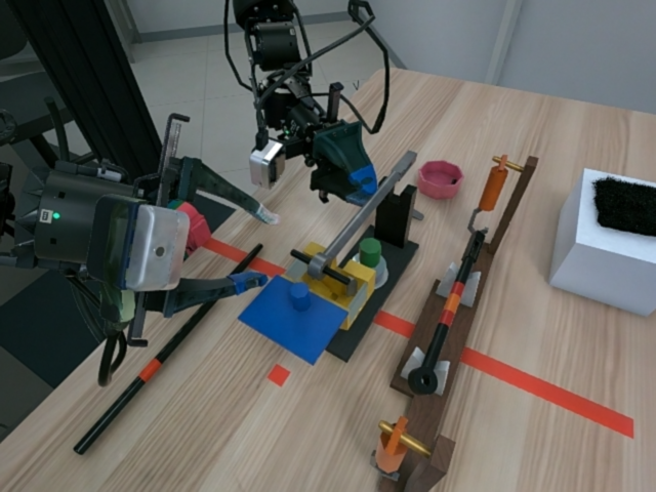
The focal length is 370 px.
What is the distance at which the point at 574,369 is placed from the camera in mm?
391

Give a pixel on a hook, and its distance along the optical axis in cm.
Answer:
[390,458], 23.7 cm

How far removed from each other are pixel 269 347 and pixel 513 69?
4.777 feet

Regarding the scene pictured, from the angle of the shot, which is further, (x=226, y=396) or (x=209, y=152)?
(x=209, y=152)

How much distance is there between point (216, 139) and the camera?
2019 millimetres

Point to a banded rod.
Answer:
[458, 290]

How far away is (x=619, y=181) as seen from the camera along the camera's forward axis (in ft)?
1.51

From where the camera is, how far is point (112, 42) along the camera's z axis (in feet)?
1.25

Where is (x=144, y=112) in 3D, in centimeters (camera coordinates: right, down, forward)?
(-22.0, -16.0, 44.0)

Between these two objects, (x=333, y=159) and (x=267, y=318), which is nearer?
(x=267, y=318)

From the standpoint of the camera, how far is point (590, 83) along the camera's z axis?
1063 millimetres

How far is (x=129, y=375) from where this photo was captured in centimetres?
40.3

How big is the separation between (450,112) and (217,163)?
1392mm

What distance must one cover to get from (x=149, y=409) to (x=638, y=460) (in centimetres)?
46.9

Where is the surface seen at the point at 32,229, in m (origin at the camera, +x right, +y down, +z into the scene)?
(-0.169, -0.010, 0.210)

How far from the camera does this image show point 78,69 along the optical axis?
1.186 ft

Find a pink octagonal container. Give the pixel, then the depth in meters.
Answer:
(427, 177), 0.607 meters

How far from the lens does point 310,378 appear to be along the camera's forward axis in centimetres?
39.4

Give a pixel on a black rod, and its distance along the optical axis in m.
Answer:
(108, 418), 0.364 m

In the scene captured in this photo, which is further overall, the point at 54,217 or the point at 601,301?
the point at 601,301

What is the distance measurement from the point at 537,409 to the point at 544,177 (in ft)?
1.28
